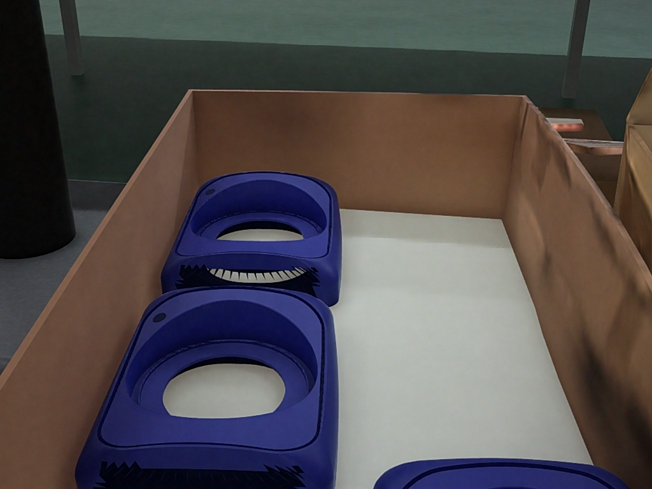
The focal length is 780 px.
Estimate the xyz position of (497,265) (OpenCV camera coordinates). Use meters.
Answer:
(0.175, 0.021, 0.791)

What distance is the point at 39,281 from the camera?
99.6 cm

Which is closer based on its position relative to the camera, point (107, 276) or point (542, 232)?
point (107, 276)

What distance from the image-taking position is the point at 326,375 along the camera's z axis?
563 millimetres

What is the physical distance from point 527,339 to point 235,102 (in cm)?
42.0

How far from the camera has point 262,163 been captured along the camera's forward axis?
90.7 centimetres

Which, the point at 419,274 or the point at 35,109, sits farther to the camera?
the point at 35,109

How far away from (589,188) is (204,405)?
1.134 ft

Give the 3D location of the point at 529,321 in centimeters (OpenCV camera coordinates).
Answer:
(18.3, 6.9, 69.8)

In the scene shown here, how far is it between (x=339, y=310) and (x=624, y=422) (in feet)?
0.947

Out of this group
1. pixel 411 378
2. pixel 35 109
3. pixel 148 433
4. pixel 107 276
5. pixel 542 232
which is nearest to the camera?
pixel 148 433

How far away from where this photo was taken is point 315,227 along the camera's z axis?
818 mm

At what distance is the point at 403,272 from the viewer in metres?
0.775

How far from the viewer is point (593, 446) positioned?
53.9 cm

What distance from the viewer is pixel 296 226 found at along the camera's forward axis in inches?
32.41

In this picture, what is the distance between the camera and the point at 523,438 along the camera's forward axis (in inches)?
22.02

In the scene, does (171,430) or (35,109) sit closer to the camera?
(171,430)

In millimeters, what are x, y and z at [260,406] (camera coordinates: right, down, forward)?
(-50, 123, 589)

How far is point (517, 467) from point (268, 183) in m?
0.473

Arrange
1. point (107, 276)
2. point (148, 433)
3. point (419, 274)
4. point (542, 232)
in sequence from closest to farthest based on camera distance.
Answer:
point (148, 433) < point (107, 276) < point (542, 232) < point (419, 274)

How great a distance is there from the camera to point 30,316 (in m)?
0.921

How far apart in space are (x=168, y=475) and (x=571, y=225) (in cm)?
37.5

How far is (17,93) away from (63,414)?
590mm
